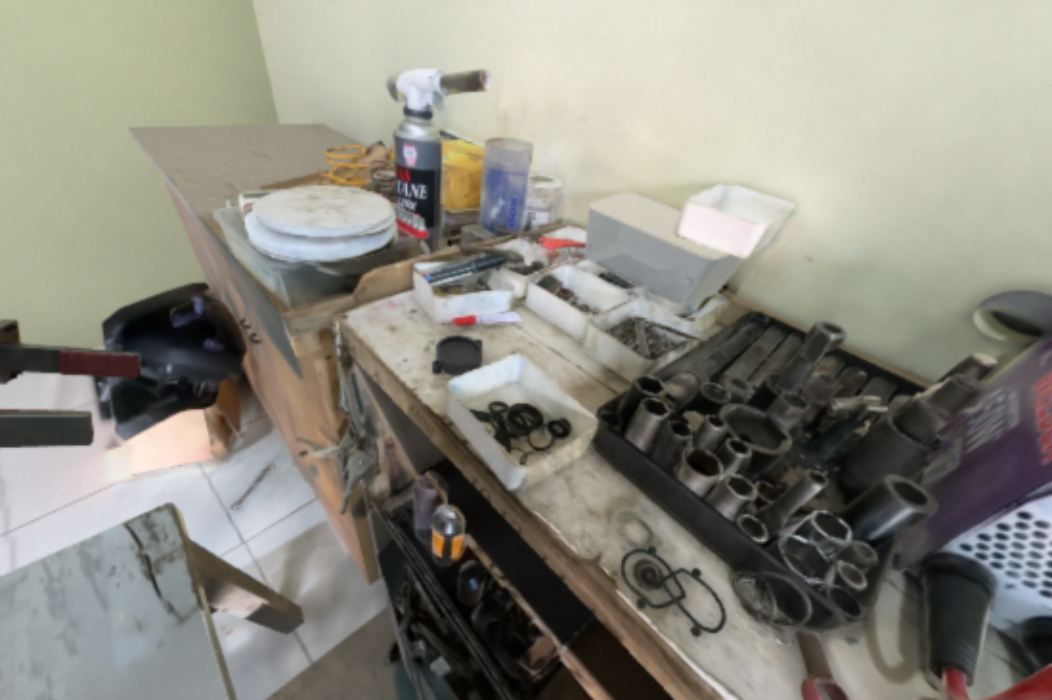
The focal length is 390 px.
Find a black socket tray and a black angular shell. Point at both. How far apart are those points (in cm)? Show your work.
Black socket tray: pixel (737, 544), depth ≈ 28.0 cm
Black angular shell: pixel (188, 362), depth ≈ 96.4 cm
Gap in the image plane ≈ 93.6 cm
Depth gap = 96.4 - 28.0 = 68.4 cm
Distance = √(gap in the image plane² + depth gap²) = √(93.6² + 68.4²) = 115.9 cm
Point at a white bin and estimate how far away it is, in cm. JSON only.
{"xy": [613, 297], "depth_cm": 53.4}
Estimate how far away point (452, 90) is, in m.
0.497
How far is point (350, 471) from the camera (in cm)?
58.0
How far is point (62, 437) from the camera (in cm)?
20.3
